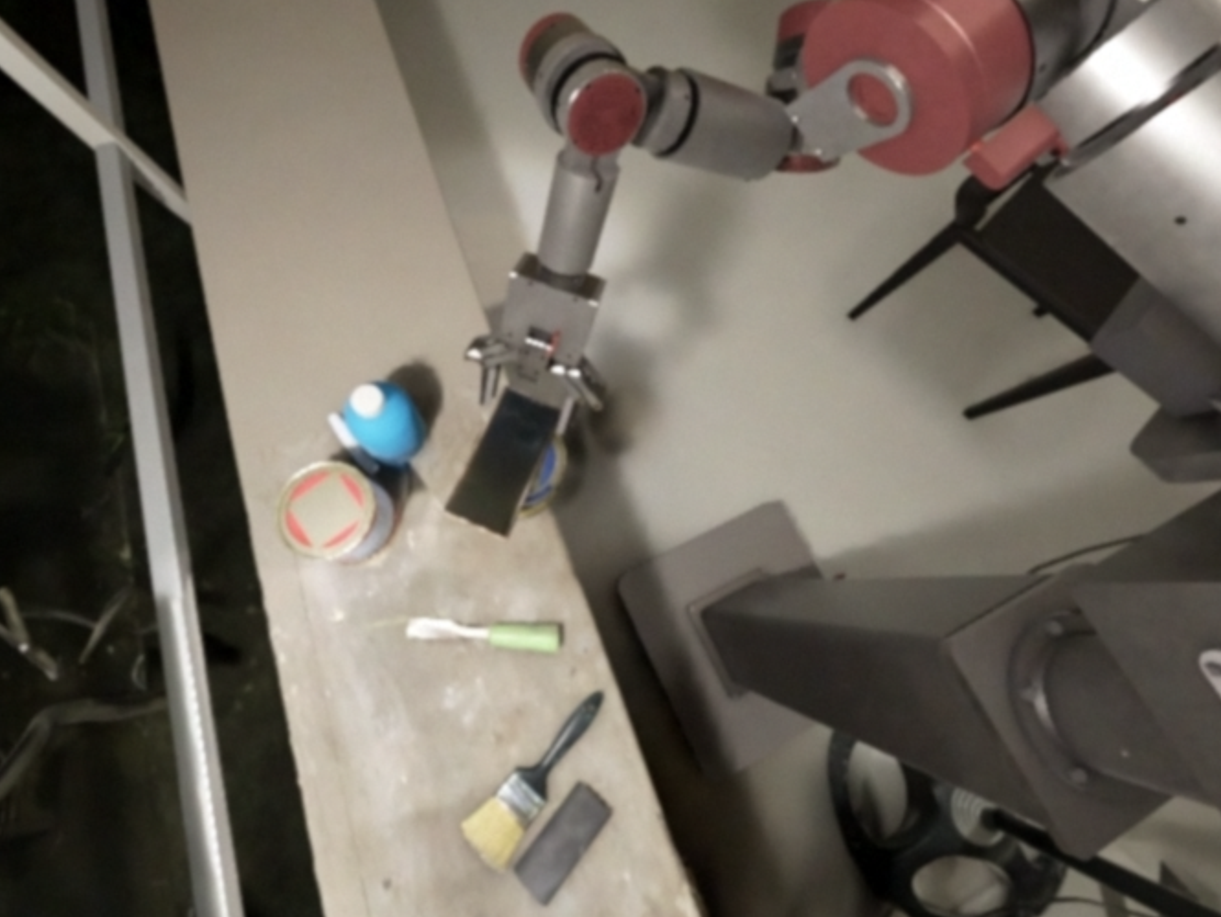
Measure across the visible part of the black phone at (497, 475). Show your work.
Physical size ≈ 16.2 cm
Opposite edges: (474, 527), (533, 397)
Size in pixels = √((533 − 474)² + (527 − 397)²) = 143 px
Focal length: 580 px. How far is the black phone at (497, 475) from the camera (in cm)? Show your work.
Depth = focal length × physical size / size in pixels = 580 × 16.2 / 143 = 65.7 cm
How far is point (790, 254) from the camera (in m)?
1.60
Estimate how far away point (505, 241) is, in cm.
155.4
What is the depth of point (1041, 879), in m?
1.12
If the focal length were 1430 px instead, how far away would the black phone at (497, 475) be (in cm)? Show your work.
Depth = focal length × physical size / size in pixels = 1430 × 16.2 / 143 = 162.0 cm
